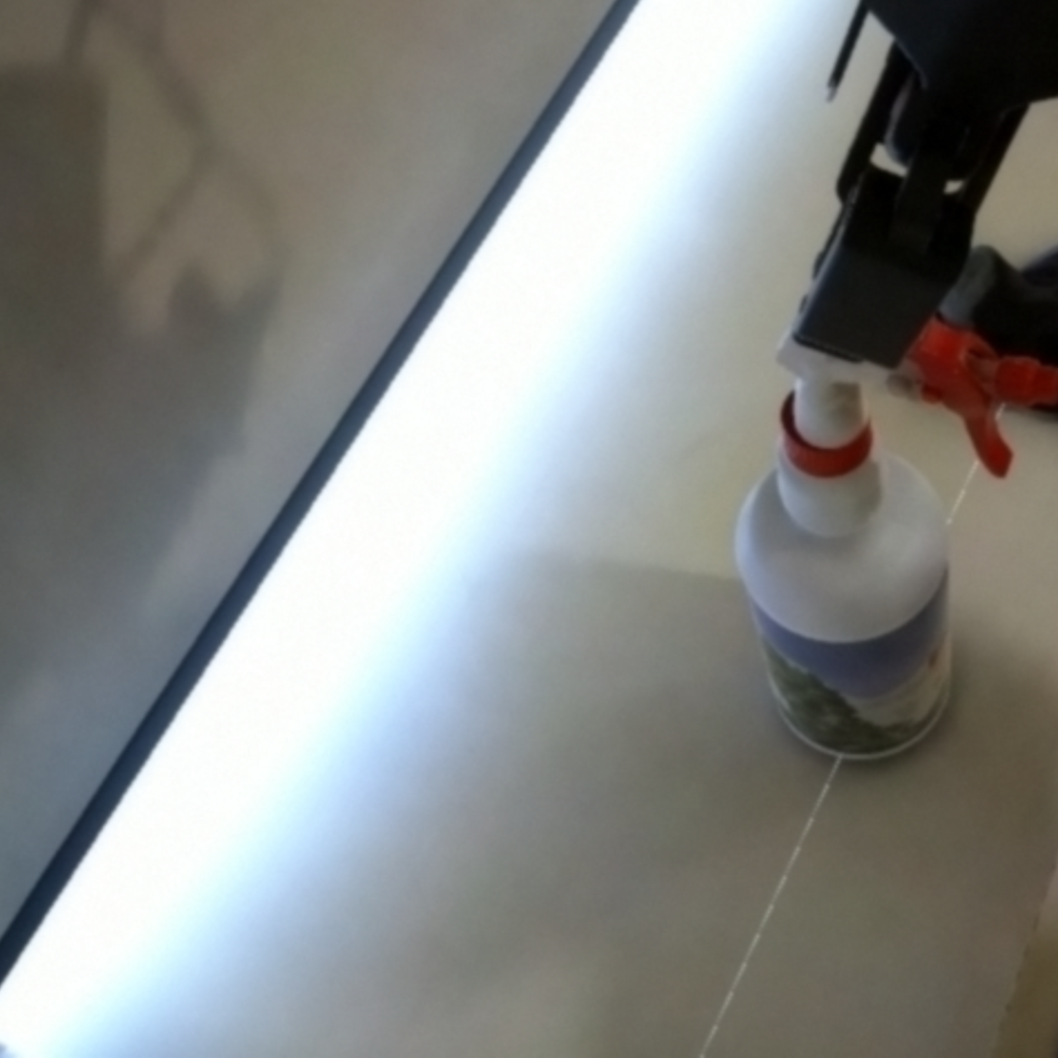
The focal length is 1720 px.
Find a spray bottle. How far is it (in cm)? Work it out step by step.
Position in the image: (809, 561)
Edges: (747, 593), (948, 588)
Apparent span = √((948 - 747)² + (593 - 588)²) = 201 px
True span ≈ 8.3 cm
Depth = focal length × true span / apparent span = 1720 × 8.3 / 201 = 71.0 cm
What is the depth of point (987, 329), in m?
0.86
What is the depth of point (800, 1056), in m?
0.74
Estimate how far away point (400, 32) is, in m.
0.83
